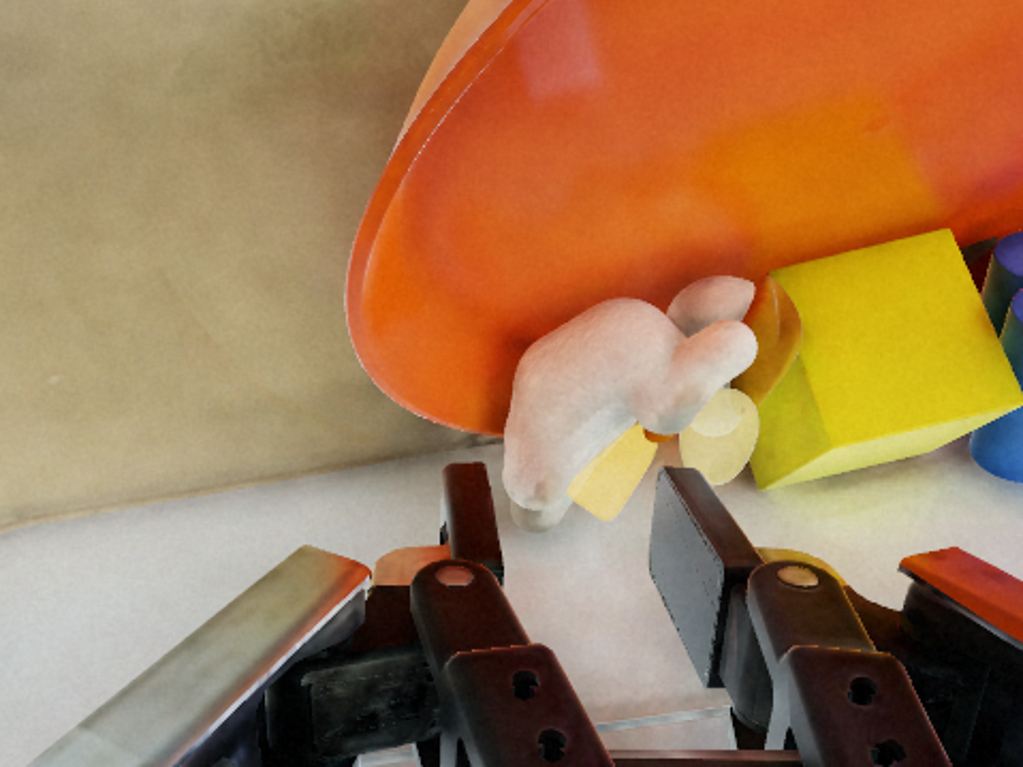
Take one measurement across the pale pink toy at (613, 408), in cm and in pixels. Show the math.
Real span ≈ 5.8 cm
Edges: (504, 433), (790, 369)
Apparent span = √((790 - 504)² + (433 - 369)²) = 293 px
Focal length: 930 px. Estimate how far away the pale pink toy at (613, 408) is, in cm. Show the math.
Distance from the camera = focal length × real span / apparent span = 930 × 5.8 / 293 = 18.4 cm
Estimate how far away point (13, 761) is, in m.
0.175
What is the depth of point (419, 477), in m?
0.231
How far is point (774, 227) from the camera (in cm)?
18.0
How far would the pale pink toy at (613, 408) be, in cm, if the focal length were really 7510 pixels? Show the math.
Distance from the camera = focal length × real span / apparent span = 7510 × 5.8 / 293 = 148.7 cm
